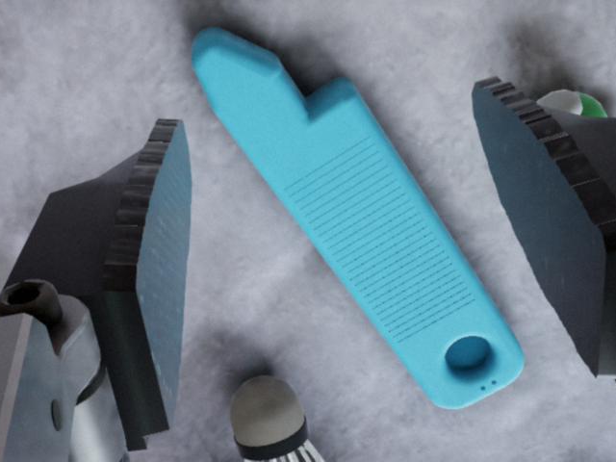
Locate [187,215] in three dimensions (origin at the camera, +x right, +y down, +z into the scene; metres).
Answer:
(-0.018, -0.002, 0.122)

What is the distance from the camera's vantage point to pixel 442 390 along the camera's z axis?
0.274m

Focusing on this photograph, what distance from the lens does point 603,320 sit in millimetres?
84

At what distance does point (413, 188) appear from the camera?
0.785 ft

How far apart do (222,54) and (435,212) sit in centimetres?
8.2

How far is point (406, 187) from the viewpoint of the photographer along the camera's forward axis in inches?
9.36

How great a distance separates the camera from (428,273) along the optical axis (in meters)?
0.252

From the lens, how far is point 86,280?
0.270ft

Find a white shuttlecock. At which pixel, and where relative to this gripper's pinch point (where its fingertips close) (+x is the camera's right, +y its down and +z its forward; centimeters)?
(268, 422), offset (-1.6, 7.7, 12.5)

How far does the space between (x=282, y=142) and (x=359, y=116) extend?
0.022 m

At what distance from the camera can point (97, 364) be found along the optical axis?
76mm

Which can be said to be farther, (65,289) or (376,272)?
(376,272)

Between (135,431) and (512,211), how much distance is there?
2.29 inches

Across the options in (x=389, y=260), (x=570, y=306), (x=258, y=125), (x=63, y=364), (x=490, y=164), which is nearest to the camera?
(x=63, y=364)

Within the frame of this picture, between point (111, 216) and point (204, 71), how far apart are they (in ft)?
0.419

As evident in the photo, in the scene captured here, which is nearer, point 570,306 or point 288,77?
point 570,306

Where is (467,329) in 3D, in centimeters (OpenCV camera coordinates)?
(5.0, 3.1, 26.3)

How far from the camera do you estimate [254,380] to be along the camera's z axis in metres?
0.272
